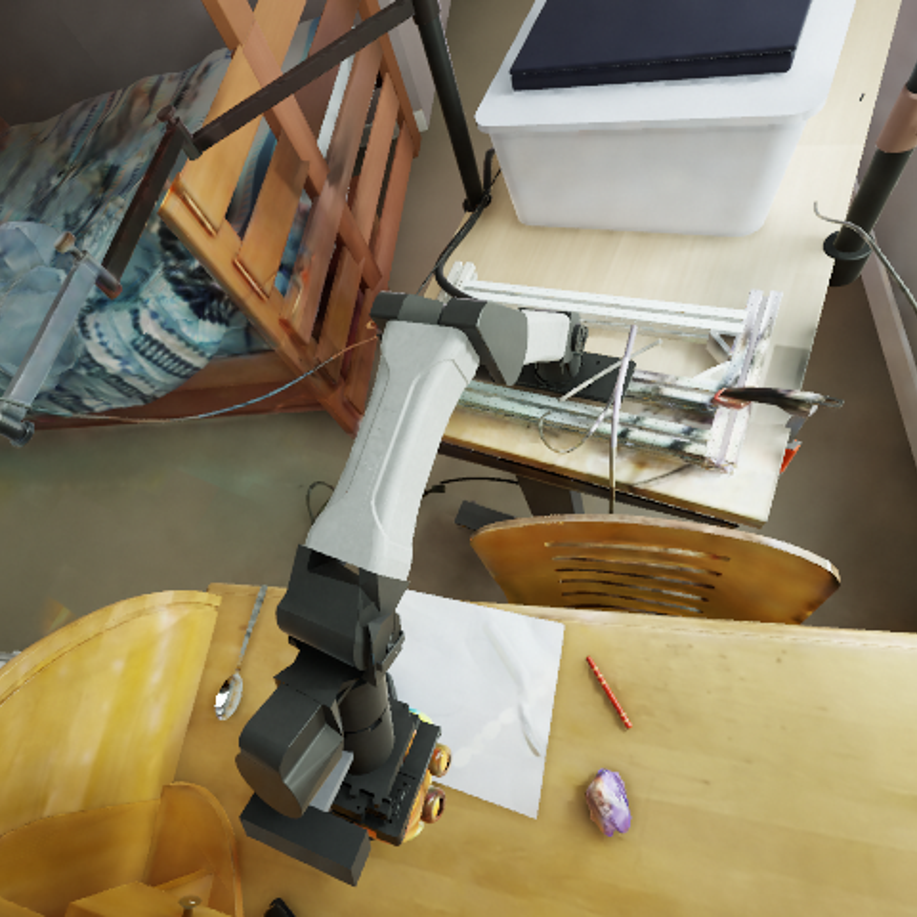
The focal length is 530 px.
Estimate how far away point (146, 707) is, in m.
0.720
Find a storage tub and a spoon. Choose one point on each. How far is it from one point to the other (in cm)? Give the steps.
Storage tub: pixel (585, 176), depth ≈ 83.3 cm
Spoon: pixel (222, 713), depth ≈ 76.8 cm
Offset across the image ≈ 97.9 cm
Depth offset = 83.3 − 76.8 = 6.5 cm
Straight-line distance = √(offset across the image² + depth offset²) = √(97.9² + 6.5²) = 98.1 cm
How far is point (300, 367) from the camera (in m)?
1.526
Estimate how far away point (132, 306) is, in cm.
156.6
